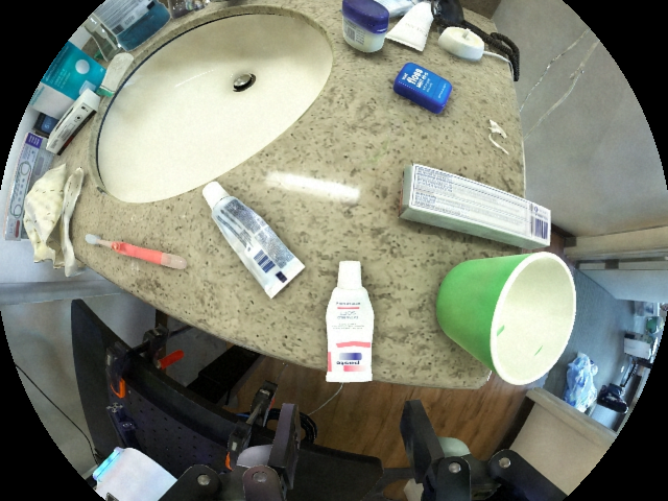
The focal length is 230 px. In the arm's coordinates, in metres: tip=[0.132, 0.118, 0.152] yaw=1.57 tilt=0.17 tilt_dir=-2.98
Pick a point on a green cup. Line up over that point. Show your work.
Green cup: pixel (515, 312)
Spot straight below the gripper: (347, 359)
Error right in the image ≈ 0.136 m
Error up in the image ≈ 0.032 m
Image right, in the arm's axes = (cos(yaw), sin(yaw)) = (cos(1.57), sin(1.57)) = (0.001, 1.000)
Image up, in the arm's axes = (-sin(yaw), cos(yaw)) = (-1.000, 0.001)
Move = error right × image right + error up × image up = 0.136 × (0.001, 1.000) + 0.032 × (-1.000, 0.001) = (-0.032, 0.136) m
Goal = tip + move = (0.132, 0.118) + (-0.032, 0.136) = (0.100, 0.254) m
Length of the move = √((-0.032)² + 0.136²) = 0.140 m
Lined up to begin with (within 0.02 m)? 0.140 ≥ 0.02, so no
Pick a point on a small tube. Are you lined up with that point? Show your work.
Small tube: pixel (259, 260)
Spot straight below the gripper: (347, 359)
Error right in the image ≈ -0.067 m
Error up in the image ≈ 0.077 m
Image right, in the arm's axes = (cos(yaw), sin(yaw)) = (cos(1.57), sin(1.57)) = (0.001, 1.000)
Image up, in the arm's axes = (-sin(yaw), cos(yaw)) = (-1.000, 0.001)
Move = error right × image right + error up × image up = -0.067 × (0.001, 1.000) + 0.077 × (-1.000, 0.001) = (-0.077, -0.067) m
Goal = tip + move = (0.132, 0.118) + (-0.077, -0.067) = (0.055, 0.051) m
Length of the move = √((-0.077)² + (-0.067)²) = 0.102 m
Lined up (within 0.02 m)? 0.102 ≥ 0.02, so no
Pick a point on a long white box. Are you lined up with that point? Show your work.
Long white box: pixel (531, 231)
Spot straight below the gripper: (347, 359)
Error right in the image ≈ 0.155 m
Error up in the image ≈ 0.098 m
Image right, in the arm's axes = (cos(yaw), sin(yaw)) = (cos(1.57), sin(1.57)) = (0.001, 1.000)
Image up, in the arm's axes = (-sin(yaw), cos(yaw)) = (-1.000, 0.001)
Move = error right × image right + error up × image up = 0.155 × (0.001, 1.000) + 0.098 × (-1.000, 0.001) = (-0.098, 0.155) m
Goal = tip + move = (0.132, 0.118) + (-0.098, 0.155) = (0.034, 0.273) m
Length of the move = √((-0.098)² + 0.155²) = 0.183 m
Lined up (within 0.02 m)? 0.183 ≥ 0.02, so no
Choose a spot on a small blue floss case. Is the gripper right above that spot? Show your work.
Small blue floss case: pixel (438, 91)
Spot straight below the gripper: (347, 359)
Error right in the image ≈ 0.089 m
Error up in the image ≈ 0.232 m
Image right, in the arm's axes = (cos(yaw), sin(yaw)) = (cos(1.57), sin(1.57)) = (0.001, 1.000)
Image up, in the arm's axes = (-sin(yaw), cos(yaw)) = (-1.000, 0.001)
Move = error right × image right + error up × image up = 0.089 × (0.001, 1.000) + 0.232 × (-1.000, 0.001) = (-0.232, 0.089) m
Goal = tip + move = (0.132, 0.118) + (-0.232, 0.089) = (-0.100, 0.207) m
Length of the move = √((-0.232)² + 0.089²) = 0.248 m
Lined up (within 0.02 m)? 0.248 ≥ 0.02, so no
